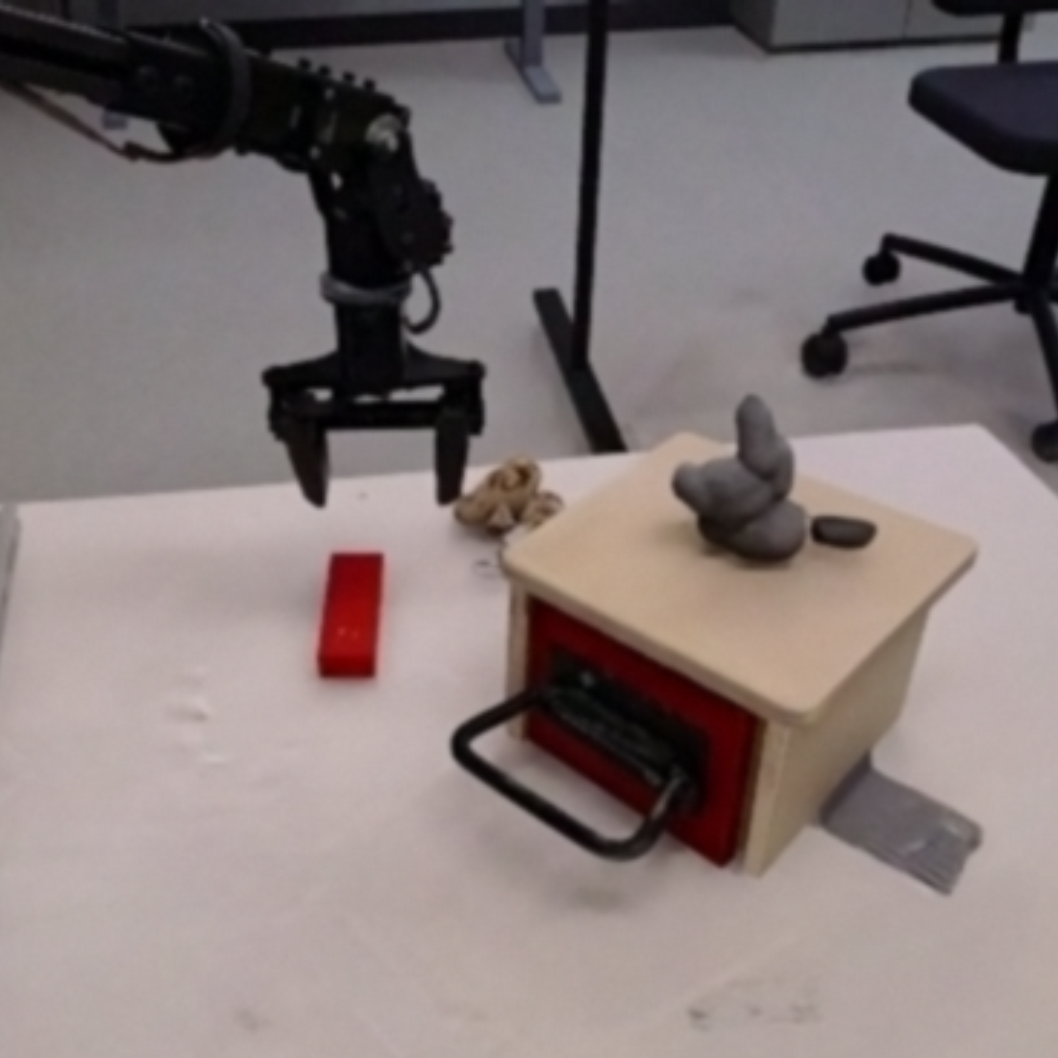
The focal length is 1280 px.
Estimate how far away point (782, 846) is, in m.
0.544
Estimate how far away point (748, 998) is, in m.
0.492
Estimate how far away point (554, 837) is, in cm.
56.0
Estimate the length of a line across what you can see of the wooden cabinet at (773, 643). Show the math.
Real size ~ 17.9 cm
Opposite edges: (576, 501), (890, 728)
Size in pixels = sqrt((890 - 576)**2 + (728 - 501)**2) = 387 px
